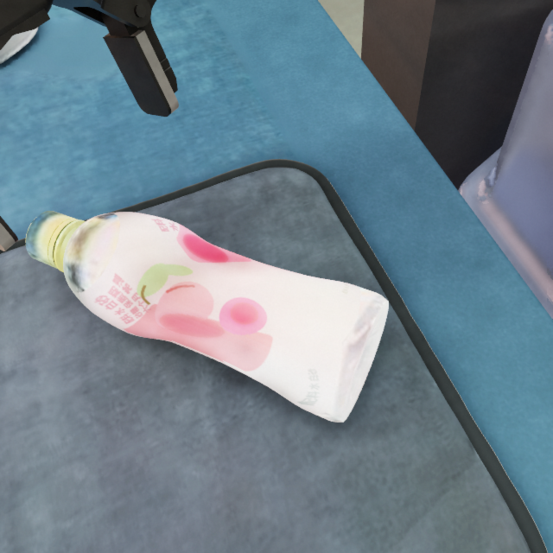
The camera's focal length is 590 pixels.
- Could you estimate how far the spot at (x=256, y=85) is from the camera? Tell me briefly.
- 45.9 cm from the camera.
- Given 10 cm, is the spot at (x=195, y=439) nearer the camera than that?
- No
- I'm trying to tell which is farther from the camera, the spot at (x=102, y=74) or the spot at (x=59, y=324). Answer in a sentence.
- The spot at (x=102, y=74) lies farther out.
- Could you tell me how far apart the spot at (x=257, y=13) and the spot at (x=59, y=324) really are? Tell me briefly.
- Approximately 32.4 cm.
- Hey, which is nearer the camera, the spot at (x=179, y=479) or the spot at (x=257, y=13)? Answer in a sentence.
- Pretty sure it's the spot at (x=179, y=479).
